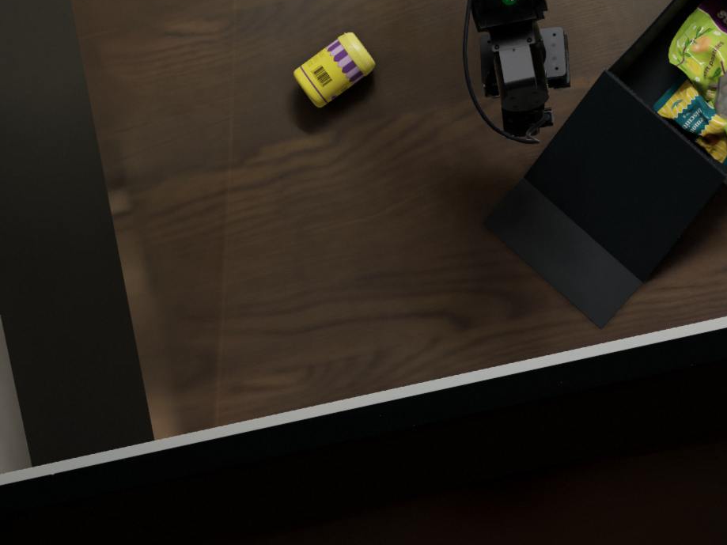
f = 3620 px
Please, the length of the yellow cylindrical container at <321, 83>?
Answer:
0.1 m
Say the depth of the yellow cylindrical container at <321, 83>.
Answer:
4.5 m
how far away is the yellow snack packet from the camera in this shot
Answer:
4.5 m
